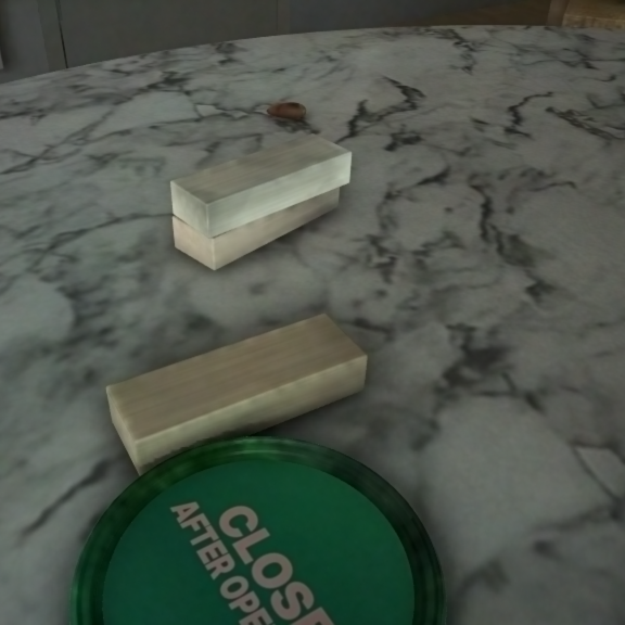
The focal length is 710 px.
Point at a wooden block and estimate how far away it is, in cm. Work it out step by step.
Location: (213, 409)
Endpoints: (118, 432), (356, 344)
Apparent size = √((356 - 118)² + (432 - 344)²) = 254 px
Actual size ≈ 7.6 cm
Depth = focal length · actual size / apparent size = 710 · 7.6 / 254 = 21.2 cm
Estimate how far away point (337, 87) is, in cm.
44.9
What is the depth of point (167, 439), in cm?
19.4
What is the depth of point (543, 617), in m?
0.167
